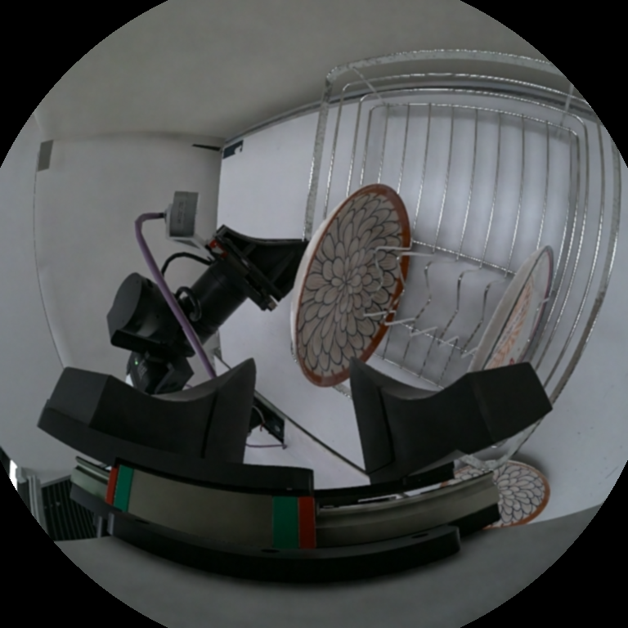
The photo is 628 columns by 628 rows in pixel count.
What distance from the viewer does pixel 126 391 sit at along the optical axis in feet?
0.12

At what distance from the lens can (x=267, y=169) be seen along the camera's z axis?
0.45 metres

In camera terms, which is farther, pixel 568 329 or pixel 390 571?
pixel 568 329

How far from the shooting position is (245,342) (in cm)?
64.9

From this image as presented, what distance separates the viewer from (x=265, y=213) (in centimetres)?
47.9

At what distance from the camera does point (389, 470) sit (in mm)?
74

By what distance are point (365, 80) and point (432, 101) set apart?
0.338 ft

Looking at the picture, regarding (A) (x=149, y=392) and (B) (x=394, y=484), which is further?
(A) (x=149, y=392)

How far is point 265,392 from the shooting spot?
643 mm

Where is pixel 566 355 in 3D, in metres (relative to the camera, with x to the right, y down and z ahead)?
(0.312, 0.051, 0.172)

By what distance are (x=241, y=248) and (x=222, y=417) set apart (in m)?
0.19

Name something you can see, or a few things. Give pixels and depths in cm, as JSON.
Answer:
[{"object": "silver wire dish rack", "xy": [326, 91], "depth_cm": 19.7}]

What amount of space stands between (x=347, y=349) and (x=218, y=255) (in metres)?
0.18

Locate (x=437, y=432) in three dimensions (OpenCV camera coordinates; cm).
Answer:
(2.7, 2.6, 4.4)

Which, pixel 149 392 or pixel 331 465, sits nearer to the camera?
pixel 149 392

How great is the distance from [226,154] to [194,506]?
0.74 metres

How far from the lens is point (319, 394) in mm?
488

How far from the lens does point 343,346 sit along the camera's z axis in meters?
0.28
